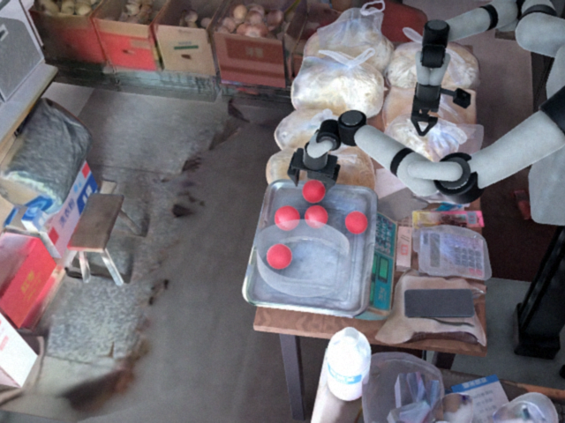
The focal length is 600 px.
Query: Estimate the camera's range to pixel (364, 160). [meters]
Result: 1.67m.
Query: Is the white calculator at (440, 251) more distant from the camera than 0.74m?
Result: Yep.
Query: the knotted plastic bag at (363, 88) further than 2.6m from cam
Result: Nope.
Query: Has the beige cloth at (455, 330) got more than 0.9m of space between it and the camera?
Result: Yep.
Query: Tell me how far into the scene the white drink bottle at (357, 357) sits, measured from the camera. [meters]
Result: 1.10m.
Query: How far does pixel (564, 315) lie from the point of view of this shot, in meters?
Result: 1.79m.
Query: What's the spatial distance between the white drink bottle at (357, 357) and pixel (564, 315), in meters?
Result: 0.99m.
